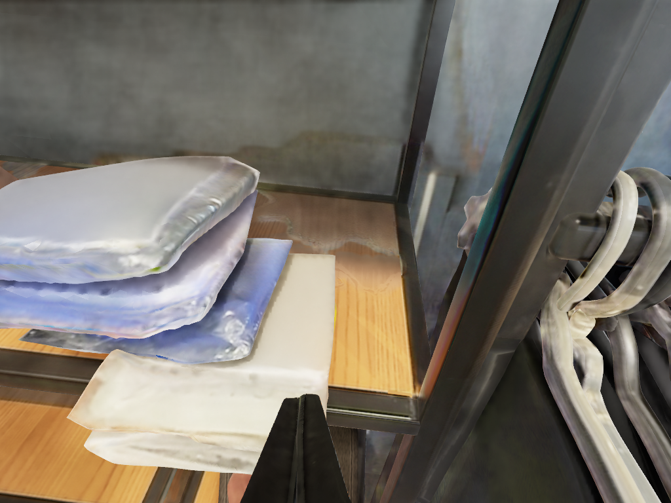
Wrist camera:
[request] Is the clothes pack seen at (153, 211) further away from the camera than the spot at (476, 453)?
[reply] no
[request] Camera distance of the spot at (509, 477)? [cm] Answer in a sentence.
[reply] The camera is 23.3 centimetres from the spot at (509, 477).
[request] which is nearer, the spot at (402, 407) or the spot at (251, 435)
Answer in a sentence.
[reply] It's the spot at (251, 435).
